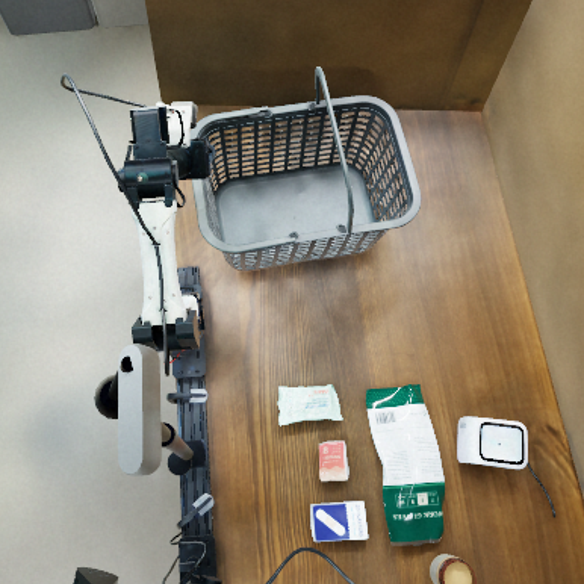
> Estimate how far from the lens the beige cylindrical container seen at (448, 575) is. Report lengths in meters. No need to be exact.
1.3 metres.
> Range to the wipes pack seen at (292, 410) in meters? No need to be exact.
1.3 metres.
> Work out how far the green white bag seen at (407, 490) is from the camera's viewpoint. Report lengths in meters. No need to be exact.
1.3 metres.
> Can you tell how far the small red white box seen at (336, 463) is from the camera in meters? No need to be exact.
1.3 metres.
